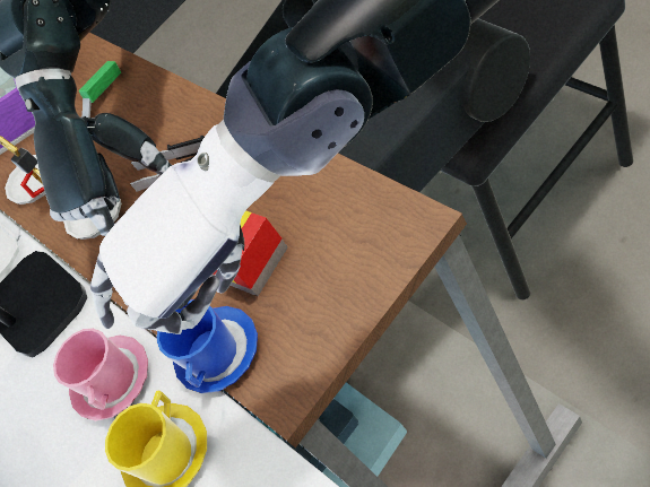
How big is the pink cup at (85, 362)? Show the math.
Physical span ≈ 7.9 cm
Opposite edges: (64, 342), (121, 396)
Apparent span = √((121 - 64)² + (396 - 342)²) = 79 px
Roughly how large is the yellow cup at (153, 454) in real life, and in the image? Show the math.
Physical span ≈ 7.9 cm
Opposite edges: (126, 407), (169, 482)
Apparent span = √((169 - 126)² + (482 - 407)²) = 86 px
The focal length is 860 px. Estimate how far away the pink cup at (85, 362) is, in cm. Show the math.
Depth = focal length · physical span / apparent span = 860 · 7.9 / 79 = 86.0 cm
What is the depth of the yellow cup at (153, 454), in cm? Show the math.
Depth = focal length · physical span / apparent span = 860 · 7.9 / 86 = 79.0 cm
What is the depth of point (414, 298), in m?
1.677
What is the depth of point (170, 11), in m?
2.481
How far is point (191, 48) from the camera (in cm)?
236.3
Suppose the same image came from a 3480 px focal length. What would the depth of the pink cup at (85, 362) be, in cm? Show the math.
Depth = focal length · physical span / apparent span = 3480 · 7.9 / 79 = 348.0 cm
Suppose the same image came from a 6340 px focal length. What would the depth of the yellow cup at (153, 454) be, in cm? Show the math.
Depth = focal length · physical span / apparent span = 6340 · 7.9 / 86 = 582.4 cm
